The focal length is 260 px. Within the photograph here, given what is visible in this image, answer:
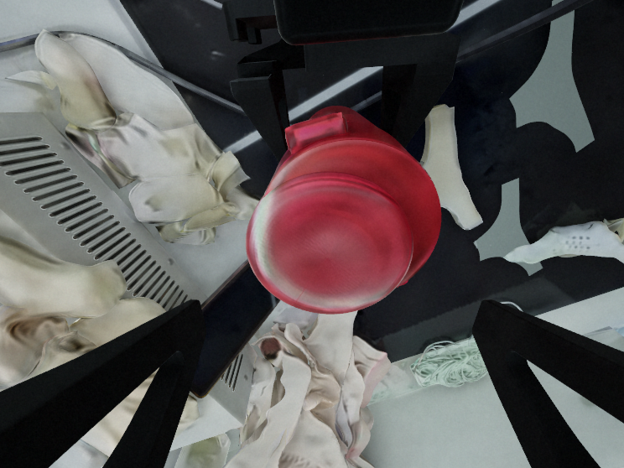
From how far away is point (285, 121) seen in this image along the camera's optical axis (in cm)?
17.8

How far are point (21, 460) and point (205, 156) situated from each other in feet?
0.90

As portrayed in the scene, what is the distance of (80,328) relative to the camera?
228 mm

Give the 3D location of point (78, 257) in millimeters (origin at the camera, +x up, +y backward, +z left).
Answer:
(-21, -230, 204)

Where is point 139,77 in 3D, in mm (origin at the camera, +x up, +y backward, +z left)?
(147, -246, 162)

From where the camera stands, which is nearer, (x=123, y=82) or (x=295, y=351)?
(x=123, y=82)

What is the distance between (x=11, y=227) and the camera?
202 millimetres

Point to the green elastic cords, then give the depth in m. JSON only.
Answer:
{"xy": [448, 363], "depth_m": 0.415}

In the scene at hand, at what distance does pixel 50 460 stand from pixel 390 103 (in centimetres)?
20.2

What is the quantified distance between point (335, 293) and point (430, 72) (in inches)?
4.39

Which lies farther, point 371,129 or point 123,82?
point 123,82

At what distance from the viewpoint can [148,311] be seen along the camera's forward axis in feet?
0.79

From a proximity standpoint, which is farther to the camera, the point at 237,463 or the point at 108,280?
the point at 237,463

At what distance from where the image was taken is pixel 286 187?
8.2 cm

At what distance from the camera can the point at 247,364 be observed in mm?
375

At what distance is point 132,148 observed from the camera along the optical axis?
10.33 inches

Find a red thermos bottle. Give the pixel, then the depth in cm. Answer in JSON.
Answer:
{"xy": [351, 184], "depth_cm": 7.9}

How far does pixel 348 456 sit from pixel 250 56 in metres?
0.52

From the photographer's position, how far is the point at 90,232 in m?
0.25
